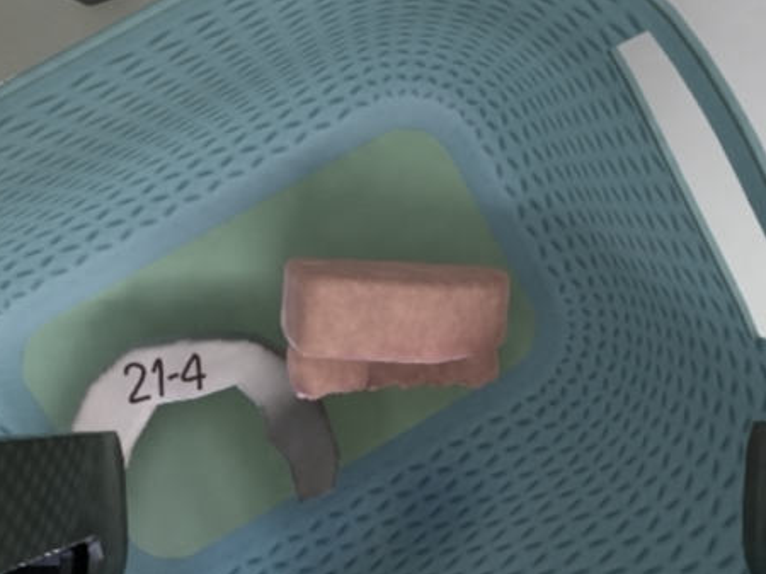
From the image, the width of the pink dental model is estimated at 27 mm.
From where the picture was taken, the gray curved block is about 171 mm away.
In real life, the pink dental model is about 47 mm long.
